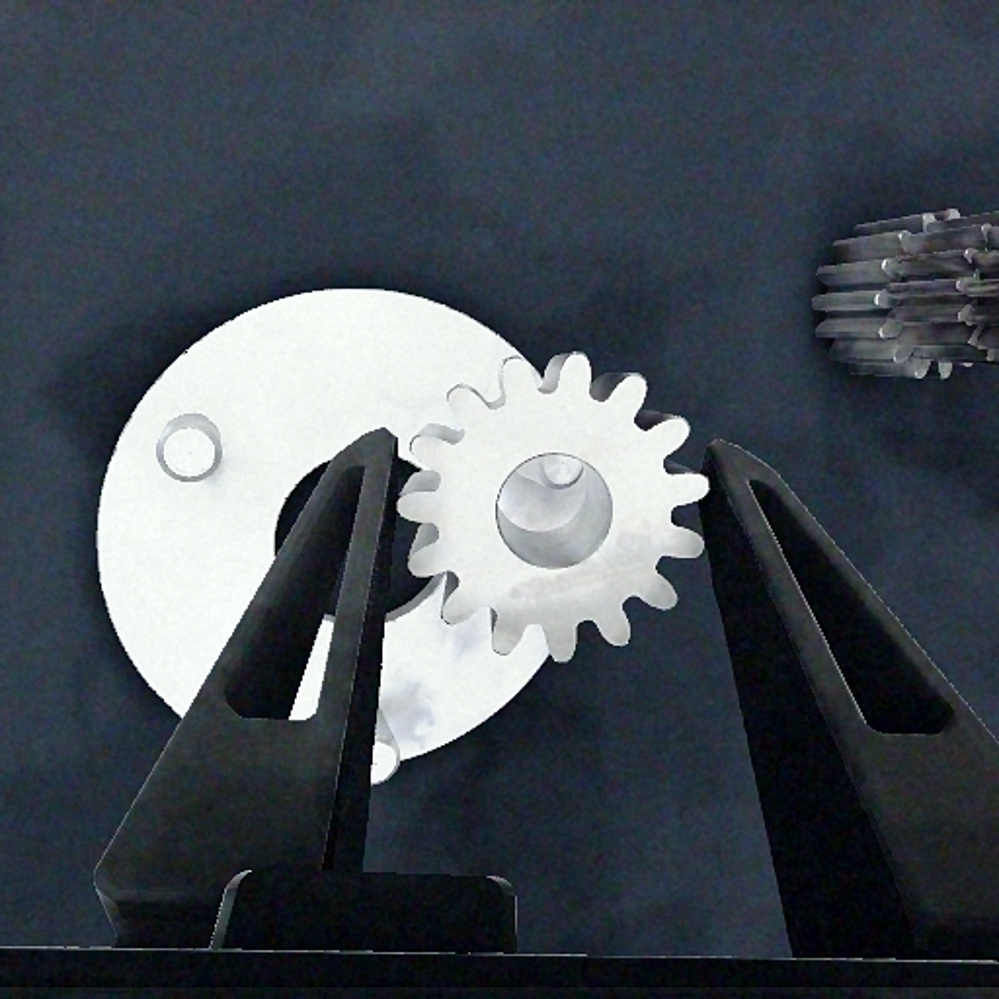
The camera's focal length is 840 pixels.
Q1. What's the along-axis gap between the gripper tips and the gear at pixel x=927, y=328? Report lengths in centimetres. Roughly is fine.
A1. 12 cm

Q2. Check whether the gear at pixel x=927, y=328 lies right of the TCP. (yes/no)
A2. yes

